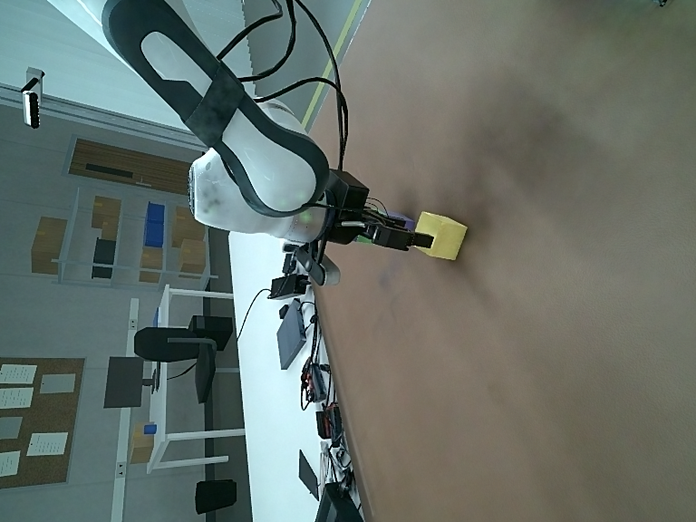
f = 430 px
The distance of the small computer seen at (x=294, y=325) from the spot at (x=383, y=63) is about 0.771 m.
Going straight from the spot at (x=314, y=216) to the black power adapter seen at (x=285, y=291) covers 0.796 m.
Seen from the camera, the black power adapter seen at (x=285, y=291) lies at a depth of 1.357 m.
